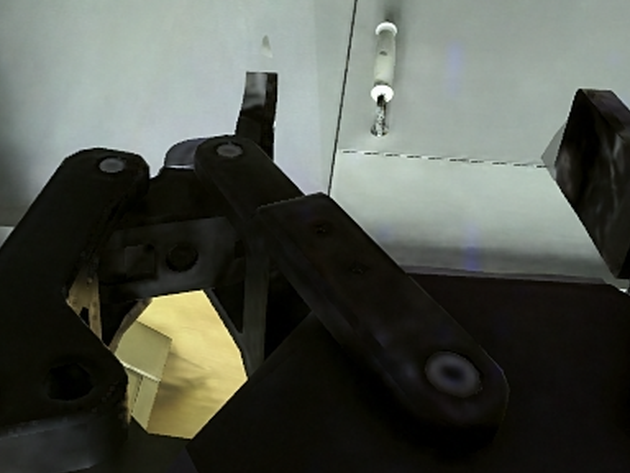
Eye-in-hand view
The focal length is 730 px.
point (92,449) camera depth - 3.0 inches
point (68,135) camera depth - 24.9 inches
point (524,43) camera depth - 27.8 inches
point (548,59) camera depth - 27.2 inches
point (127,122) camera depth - 25.3 inches
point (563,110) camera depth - 25.5 inches
